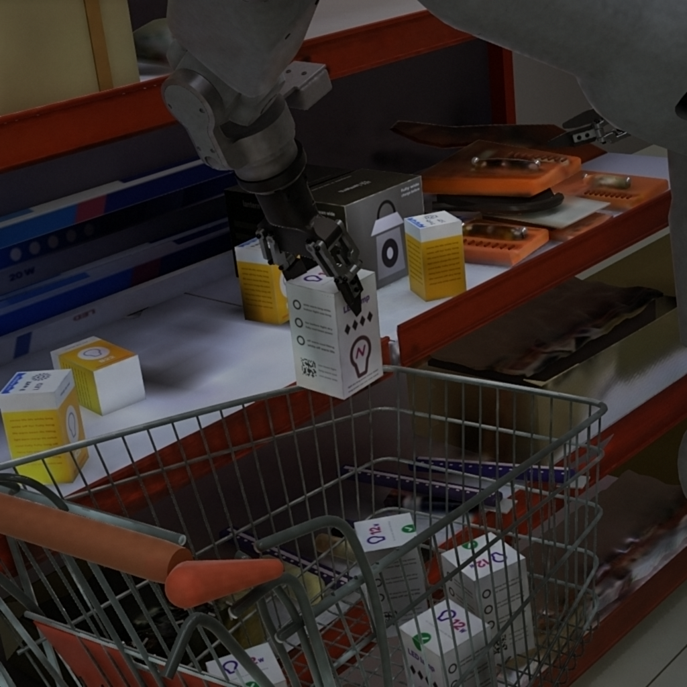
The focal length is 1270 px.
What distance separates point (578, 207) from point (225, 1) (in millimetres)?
1104

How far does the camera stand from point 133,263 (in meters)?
1.756

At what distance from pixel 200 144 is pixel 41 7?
0.265 metres

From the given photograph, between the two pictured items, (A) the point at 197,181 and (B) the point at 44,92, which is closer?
(B) the point at 44,92

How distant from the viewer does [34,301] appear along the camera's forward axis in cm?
164.9

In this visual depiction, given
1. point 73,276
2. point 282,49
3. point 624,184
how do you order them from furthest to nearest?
point 624,184, point 73,276, point 282,49

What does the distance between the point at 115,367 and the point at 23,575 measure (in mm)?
311

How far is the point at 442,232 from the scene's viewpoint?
1640mm

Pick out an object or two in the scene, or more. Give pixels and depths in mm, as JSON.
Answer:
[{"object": "orange pack", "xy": [448, 177], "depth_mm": 1899}, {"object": "white box", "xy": [343, 365], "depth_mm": 1286}, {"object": "long tube light box", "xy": [169, 221], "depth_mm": 1874}, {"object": "wire shopping cart", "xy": [123, 543], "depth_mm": 755}]

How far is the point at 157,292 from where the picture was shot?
5.807 feet

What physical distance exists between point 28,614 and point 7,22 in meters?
0.561

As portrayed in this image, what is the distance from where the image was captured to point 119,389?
1433mm

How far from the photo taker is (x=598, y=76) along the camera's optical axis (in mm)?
861

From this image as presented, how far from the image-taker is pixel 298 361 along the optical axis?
1.322 meters

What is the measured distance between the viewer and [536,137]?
2.092 meters

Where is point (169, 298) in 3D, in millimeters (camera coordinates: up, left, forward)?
(64, 244, 1788)

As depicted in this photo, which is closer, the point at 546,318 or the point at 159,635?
the point at 159,635

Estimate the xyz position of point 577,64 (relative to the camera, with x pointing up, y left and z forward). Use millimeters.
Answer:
(186, -156, 850)
